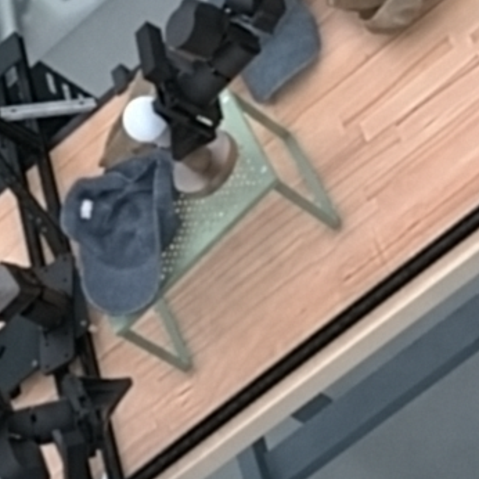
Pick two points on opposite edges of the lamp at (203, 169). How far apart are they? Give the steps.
Real size ≈ 9.9 cm
Endpoints: (180, 190), (236, 143)
Size in the image = √((236 - 180)² + (190 - 143)²) = 73 px
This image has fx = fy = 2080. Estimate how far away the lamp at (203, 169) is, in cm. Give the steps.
Distance = focal length · real size / size in the image = 2080 · 9.9 / 73 = 282.1 cm
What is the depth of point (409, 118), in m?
2.926
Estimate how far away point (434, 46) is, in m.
2.961
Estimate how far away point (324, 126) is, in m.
3.034
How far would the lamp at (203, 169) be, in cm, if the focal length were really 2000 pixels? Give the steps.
Distance = focal length · real size / size in the image = 2000 · 9.9 / 73 = 271.2 cm
